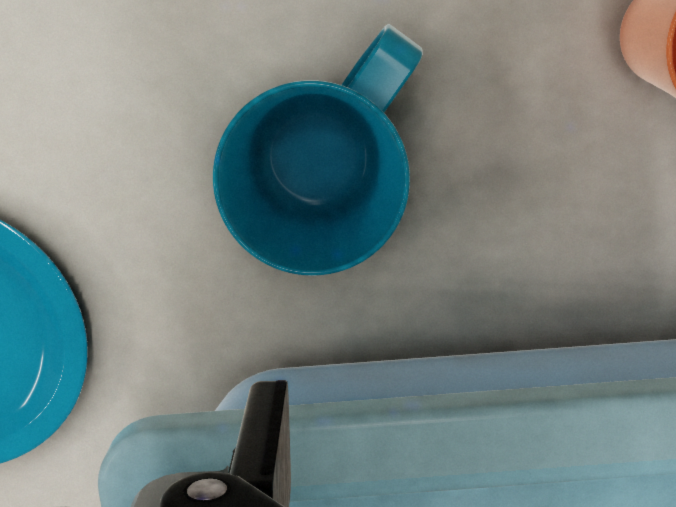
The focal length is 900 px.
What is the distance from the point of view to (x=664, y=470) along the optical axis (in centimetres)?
23.6

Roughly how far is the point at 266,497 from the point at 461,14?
212 millimetres

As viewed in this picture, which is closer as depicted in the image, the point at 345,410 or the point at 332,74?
the point at 345,410

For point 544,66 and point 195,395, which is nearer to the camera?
point 544,66

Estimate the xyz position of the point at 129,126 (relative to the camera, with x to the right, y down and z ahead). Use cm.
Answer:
(-6.8, -4.1, 29.5)

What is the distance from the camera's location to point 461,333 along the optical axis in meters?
0.316

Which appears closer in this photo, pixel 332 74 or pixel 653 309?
pixel 332 74

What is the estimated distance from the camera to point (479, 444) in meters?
0.233

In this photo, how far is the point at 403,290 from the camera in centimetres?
31.1

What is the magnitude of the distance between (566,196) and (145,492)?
215 mm

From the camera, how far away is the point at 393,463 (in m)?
0.234

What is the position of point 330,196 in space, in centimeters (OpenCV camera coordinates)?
(-0.2, -1.9, 29.8)

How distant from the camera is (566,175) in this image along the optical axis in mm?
301

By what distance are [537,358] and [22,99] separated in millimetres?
188

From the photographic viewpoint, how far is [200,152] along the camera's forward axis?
29.7 centimetres

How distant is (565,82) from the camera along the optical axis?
292 mm

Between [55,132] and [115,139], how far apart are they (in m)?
0.019
